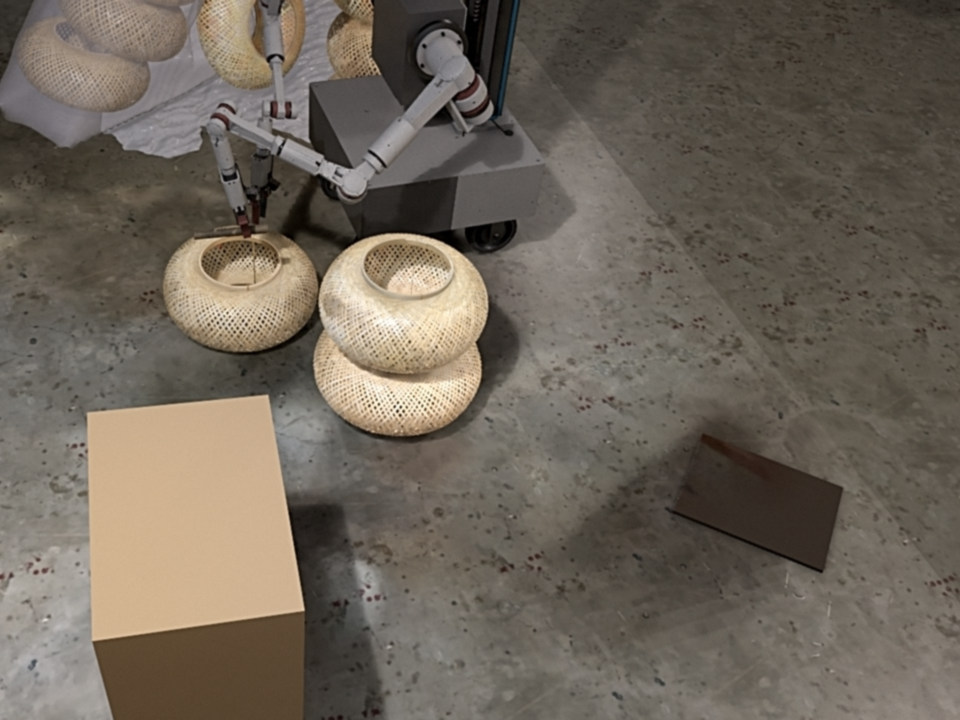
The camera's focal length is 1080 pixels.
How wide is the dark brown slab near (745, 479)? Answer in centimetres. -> My estimate is 40 cm.
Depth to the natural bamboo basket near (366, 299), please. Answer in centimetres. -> Around 264 cm.
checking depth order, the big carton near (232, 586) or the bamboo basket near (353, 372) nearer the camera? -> Going with the big carton.
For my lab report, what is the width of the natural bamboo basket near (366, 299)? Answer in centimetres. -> About 43 cm across.
